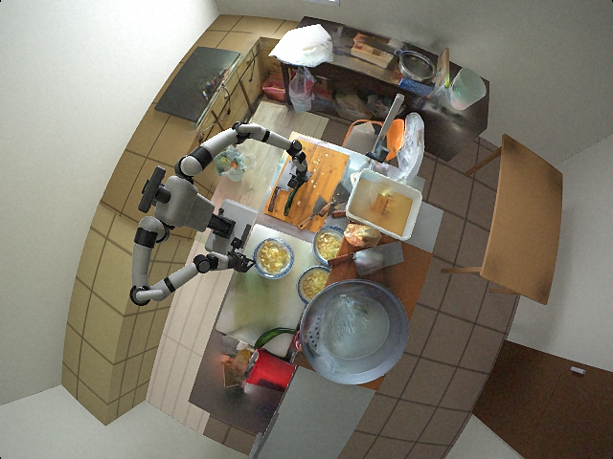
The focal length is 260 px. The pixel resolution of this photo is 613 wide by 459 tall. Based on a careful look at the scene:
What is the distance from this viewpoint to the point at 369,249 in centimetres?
110.0

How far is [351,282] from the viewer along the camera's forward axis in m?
1.08

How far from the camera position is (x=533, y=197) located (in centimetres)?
144.8

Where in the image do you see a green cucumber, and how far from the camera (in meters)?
(269, 334), 1.303 meters

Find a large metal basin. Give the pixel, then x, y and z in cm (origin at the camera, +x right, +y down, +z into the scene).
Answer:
[340, 326], at (13.6, 39.0, 100.2)

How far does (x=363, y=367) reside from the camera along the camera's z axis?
102.1cm

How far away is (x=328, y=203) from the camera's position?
144.2 cm

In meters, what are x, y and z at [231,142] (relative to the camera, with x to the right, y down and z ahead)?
(-0.317, -0.365, 1.039)

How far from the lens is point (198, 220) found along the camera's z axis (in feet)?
4.04

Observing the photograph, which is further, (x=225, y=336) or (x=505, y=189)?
(x=505, y=189)

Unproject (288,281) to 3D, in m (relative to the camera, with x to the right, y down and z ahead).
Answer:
(-0.094, 0.278, 1.382)

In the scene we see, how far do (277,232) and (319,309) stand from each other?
1.708 ft

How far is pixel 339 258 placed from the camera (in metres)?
1.08

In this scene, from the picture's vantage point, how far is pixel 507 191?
146.4 centimetres

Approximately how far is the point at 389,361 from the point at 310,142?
1241 millimetres

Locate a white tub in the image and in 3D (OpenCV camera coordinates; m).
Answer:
(372, 199), at (0.288, -0.133, 1.128)

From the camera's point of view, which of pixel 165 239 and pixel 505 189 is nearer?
pixel 165 239

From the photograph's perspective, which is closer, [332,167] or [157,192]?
[157,192]

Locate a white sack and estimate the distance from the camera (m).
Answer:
[304, 53], 1.609 m

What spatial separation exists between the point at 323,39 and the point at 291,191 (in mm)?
1249

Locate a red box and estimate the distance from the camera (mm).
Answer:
[263, 360], 1275 mm

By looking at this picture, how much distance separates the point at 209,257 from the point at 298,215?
57.4 cm

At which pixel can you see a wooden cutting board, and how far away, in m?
[328,178], 1.464 m
